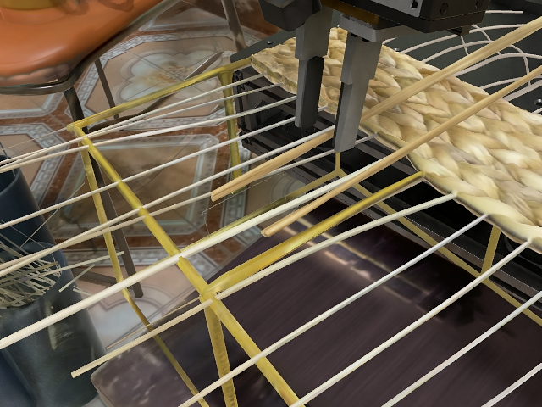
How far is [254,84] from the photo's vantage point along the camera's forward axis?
0.739 m

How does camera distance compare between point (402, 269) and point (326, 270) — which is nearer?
point (402, 269)

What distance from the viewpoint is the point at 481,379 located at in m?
0.419

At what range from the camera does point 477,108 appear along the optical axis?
0.378 m

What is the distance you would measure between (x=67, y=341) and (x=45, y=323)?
0.469 m

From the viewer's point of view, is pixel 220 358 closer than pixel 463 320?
Yes

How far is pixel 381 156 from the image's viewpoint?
612mm

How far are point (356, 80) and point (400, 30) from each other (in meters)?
0.039

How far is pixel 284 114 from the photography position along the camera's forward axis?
0.819 meters

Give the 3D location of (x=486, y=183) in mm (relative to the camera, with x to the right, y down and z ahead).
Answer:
(123, -11, 329)

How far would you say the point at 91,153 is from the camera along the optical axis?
39.2 centimetres

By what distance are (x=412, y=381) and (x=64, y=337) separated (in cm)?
46.1

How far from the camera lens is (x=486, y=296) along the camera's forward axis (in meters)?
0.474

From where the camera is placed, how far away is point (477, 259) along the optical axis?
1.912 feet

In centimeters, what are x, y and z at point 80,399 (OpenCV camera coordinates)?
(-26.1, 26.8, 78.6)

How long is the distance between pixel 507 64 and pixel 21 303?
2.040 feet

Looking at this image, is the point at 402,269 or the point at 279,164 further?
the point at 279,164
